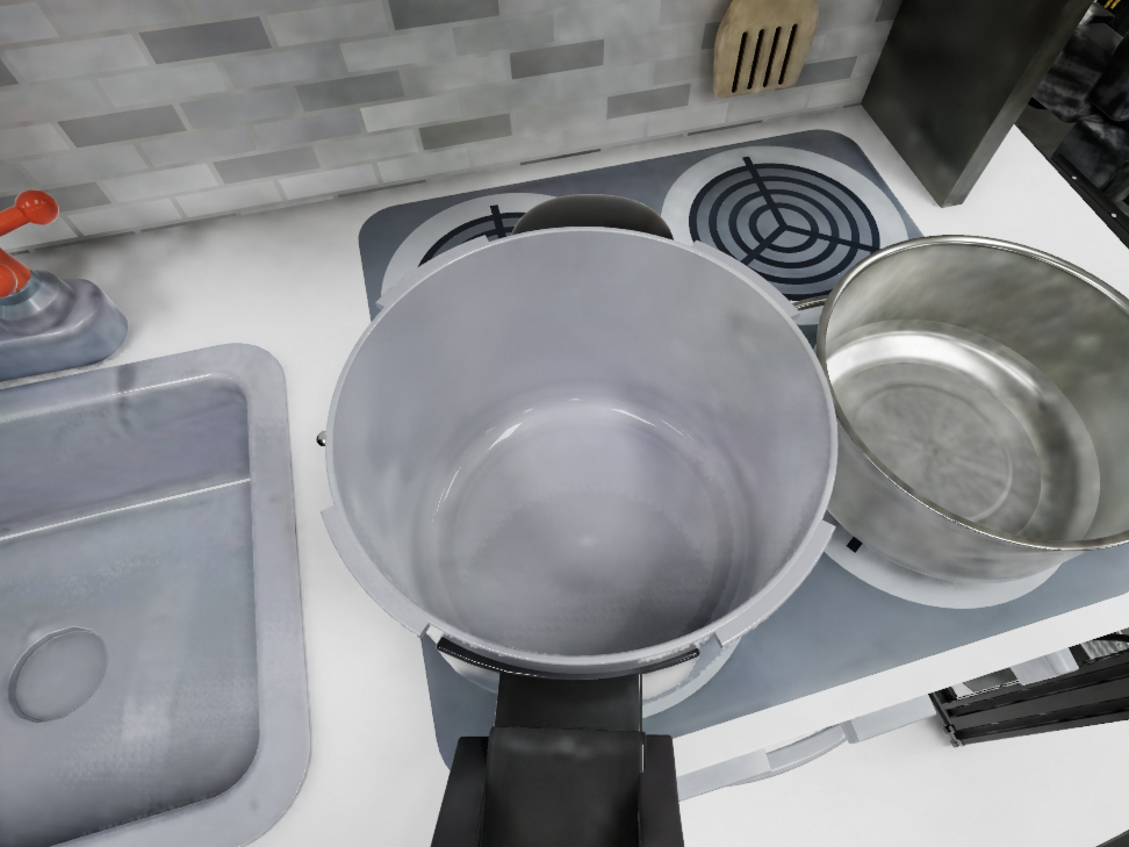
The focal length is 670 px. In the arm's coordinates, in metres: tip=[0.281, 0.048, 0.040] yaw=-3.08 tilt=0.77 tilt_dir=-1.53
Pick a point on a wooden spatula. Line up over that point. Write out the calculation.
Wooden spatula: at (753, 35)
Going straight down, the gripper lands at: (571, 785)
Error right in the picture ≈ 0.078 m
Error up in the picture ≈ 0.296 m
Picture right, in the arm's axes = (cos(yaw), sin(yaw)) = (cos(-3.08), sin(-3.08)) = (-0.998, -0.062)
Picture up, in the arm's axes = (-sin(yaw), cos(yaw)) = (0.062, -0.998)
Move = error right · picture right + error up · picture up = 0.078 · (-0.998, -0.062) + 0.296 · (0.062, -0.998) = (-0.059, -0.300) m
Goal = tip + move = (0.281, 0.048) + (-0.059, -0.300) = (0.222, -0.252) m
Length of the move = √((-0.059)² + (-0.300)²) = 0.306 m
Lined up already (within 0.02 m)? 0.306 ≥ 0.02, so no
